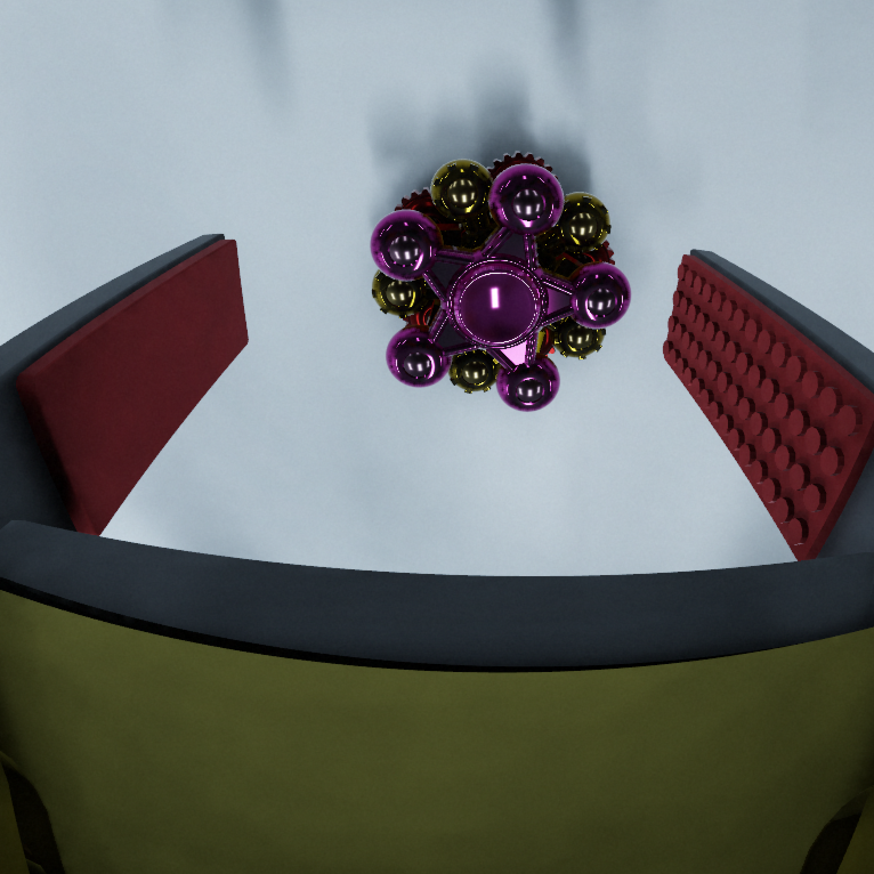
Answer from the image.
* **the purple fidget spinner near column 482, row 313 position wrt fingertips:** right: 7 mm, down: 20 mm, forward: 31 mm
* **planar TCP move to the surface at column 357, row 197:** left: 33 mm, up: 7 mm
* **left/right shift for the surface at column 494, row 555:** right: 19 mm
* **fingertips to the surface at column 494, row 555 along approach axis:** 78 mm
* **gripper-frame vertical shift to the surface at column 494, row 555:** down: 162 mm
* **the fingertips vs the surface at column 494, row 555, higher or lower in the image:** higher
